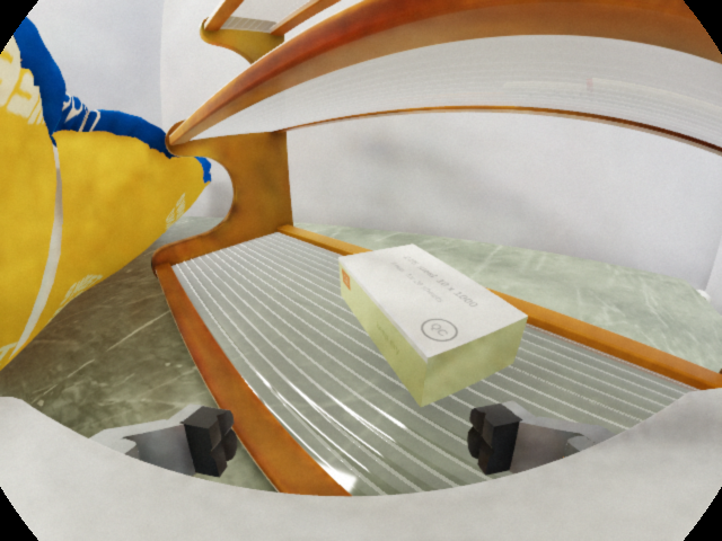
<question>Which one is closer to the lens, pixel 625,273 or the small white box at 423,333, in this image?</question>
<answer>the small white box at 423,333</answer>
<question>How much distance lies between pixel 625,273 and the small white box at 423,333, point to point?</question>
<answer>0.359 m</answer>
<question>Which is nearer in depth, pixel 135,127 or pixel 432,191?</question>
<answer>pixel 135,127</answer>
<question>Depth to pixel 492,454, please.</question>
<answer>0.065 m</answer>
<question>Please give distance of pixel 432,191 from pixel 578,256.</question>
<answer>0.232 m</answer>
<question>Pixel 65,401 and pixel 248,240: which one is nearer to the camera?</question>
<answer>pixel 65,401</answer>
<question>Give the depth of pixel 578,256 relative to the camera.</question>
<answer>0.327 m</answer>
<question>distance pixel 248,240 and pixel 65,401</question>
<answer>0.272 m</answer>
